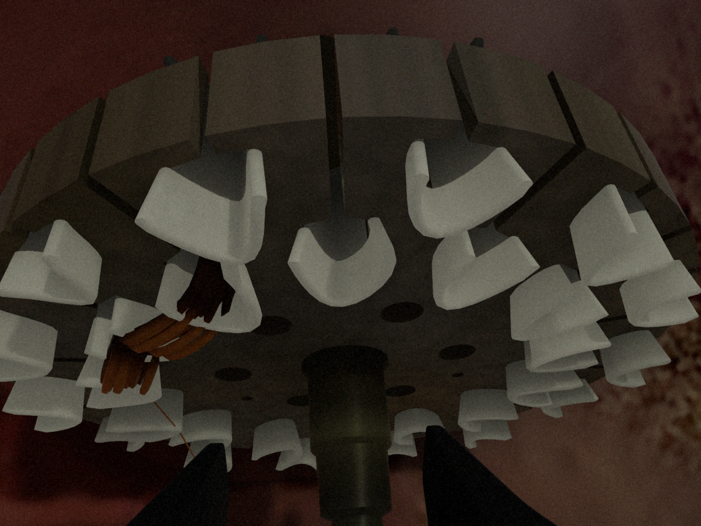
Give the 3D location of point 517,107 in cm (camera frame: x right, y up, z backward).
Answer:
(2.0, 1.9, -6.6)

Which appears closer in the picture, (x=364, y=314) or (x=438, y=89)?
(x=438, y=89)

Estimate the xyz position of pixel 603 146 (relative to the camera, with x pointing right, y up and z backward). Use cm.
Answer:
(3.3, 1.5, -7.0)

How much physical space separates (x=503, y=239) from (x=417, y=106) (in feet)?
0.099

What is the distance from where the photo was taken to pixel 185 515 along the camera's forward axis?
0.261 ft

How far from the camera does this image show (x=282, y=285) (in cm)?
8.8

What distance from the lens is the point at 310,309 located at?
0.315ft

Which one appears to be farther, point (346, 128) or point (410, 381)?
point (410, 381)

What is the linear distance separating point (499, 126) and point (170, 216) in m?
0.039

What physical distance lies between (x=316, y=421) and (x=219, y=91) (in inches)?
2.63

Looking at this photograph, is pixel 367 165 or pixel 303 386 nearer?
pixel 367 165

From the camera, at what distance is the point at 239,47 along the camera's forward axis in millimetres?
68

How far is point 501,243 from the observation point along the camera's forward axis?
0.083 meters

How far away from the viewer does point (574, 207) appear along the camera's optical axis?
77mm

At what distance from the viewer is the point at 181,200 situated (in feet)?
0.210

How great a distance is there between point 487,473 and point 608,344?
3.6 cm

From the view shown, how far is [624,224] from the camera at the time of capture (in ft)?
0.225
